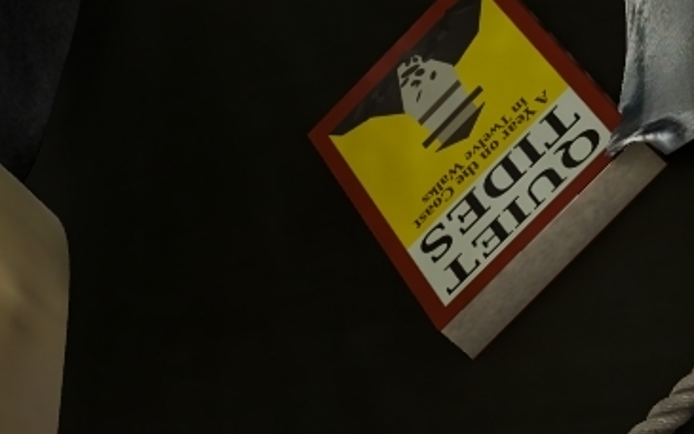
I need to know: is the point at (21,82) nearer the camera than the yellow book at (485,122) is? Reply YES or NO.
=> NO.
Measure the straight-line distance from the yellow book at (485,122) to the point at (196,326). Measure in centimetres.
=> Roughly 17.7 cm.
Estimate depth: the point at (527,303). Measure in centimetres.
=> Roughly 108.7 cm.
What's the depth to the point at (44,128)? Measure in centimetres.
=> Roughly 139.3 cm.
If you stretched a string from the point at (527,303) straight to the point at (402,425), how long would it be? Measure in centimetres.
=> Roughly 6.8 cm.
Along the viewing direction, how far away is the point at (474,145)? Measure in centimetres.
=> Roughly 113.6 cm.
